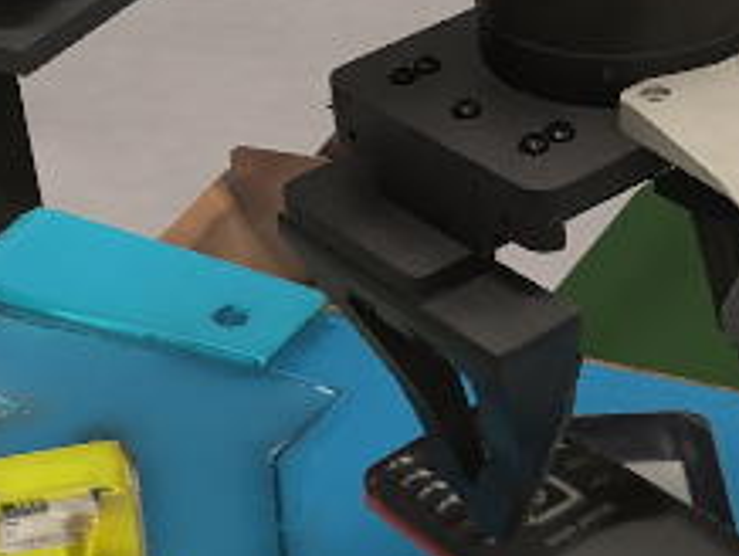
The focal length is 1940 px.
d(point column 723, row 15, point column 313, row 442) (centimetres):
28.2
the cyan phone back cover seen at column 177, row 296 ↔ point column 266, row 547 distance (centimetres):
13.3
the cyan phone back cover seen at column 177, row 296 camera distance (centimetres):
66.7
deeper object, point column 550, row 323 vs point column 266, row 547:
point column 266, row 547
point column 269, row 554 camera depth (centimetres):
55.9
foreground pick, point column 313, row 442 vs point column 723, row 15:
point column 723, row 15
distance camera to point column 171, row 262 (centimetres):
68.6
